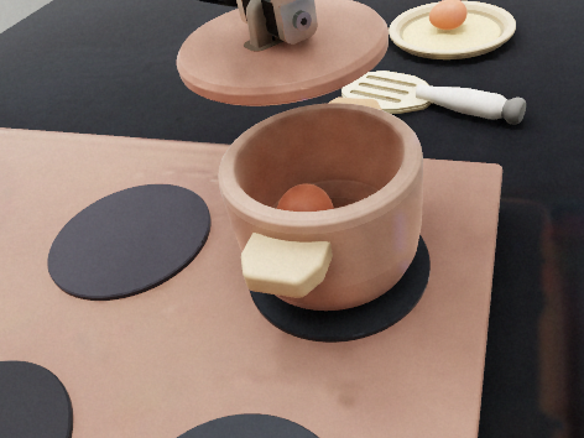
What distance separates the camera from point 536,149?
15.90 inches

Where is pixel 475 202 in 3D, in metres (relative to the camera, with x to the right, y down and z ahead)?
(0.110, -0.010, 0.317)

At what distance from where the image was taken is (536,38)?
21.03 inches

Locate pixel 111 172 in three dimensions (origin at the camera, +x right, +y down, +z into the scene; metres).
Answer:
(-0.130, -0.034, 0.404)

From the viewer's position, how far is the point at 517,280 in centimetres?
31.5

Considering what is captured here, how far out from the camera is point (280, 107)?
511 millimetres

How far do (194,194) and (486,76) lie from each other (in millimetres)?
304

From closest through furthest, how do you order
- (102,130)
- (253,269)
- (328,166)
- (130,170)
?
1. (253,269)
2. (328,166)
3. (130,170)
4. (102,130)

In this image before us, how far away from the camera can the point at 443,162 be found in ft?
1.150

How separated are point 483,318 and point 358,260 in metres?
0.073

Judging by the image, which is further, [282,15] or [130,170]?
[130,170]

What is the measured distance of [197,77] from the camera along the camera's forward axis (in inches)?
9.11

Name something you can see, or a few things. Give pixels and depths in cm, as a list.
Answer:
- pink pot lid (287, 69): 22.4 cm
- cream plate (474, 40): 54.0 cm
- egg (444, 20): 54.7 cm

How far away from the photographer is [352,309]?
0.882 ft

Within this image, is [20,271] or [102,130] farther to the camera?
[102,130]

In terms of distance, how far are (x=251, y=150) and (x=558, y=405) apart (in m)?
0.198

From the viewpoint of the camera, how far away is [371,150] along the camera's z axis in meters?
0.288

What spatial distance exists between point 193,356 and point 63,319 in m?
0.083
